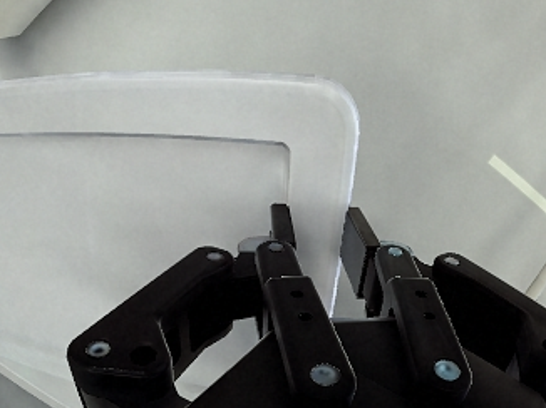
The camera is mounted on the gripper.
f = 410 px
Which one's further back, point (499,211) or point (458,358)?
=> point (499,211)
Depth estimate for point (76,132), please. [millimetres] Just the number.
=> 162
How far does point (146,360) lie from the point of view of this shot in millimetres? Just the number.
=> 79
How much distance separates the camera from point (504,7) in millimetres? Just the number.
=> 219
hey which is further back, point (183,367) or point (29,163)
=> point (29,163)
what's the real distance point (146,360) to point (183,367)
[millimetres] Just the number.
=> 28
Please determine how far apart point (499,211) and point (29,163) are. [millimetres] Just the number.
=> 309
